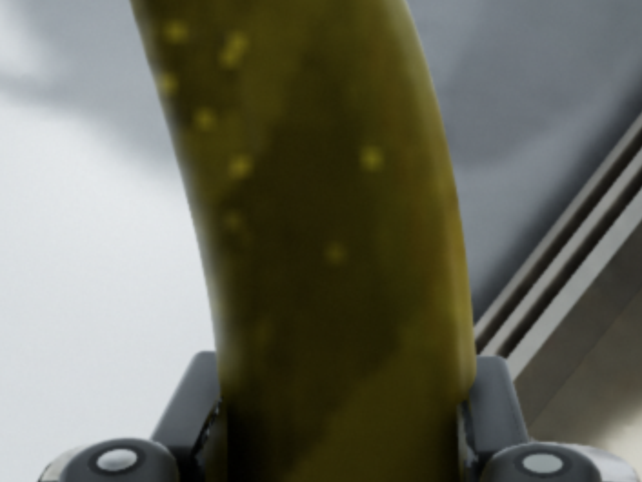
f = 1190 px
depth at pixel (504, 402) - 14.9 cm
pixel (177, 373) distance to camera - 29.9 cm
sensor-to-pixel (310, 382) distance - 14.2 cm
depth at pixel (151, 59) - 14.6 cm
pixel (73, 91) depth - 28.4 cm
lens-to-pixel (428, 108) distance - 14.7 cm
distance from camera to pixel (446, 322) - 14.7 cm
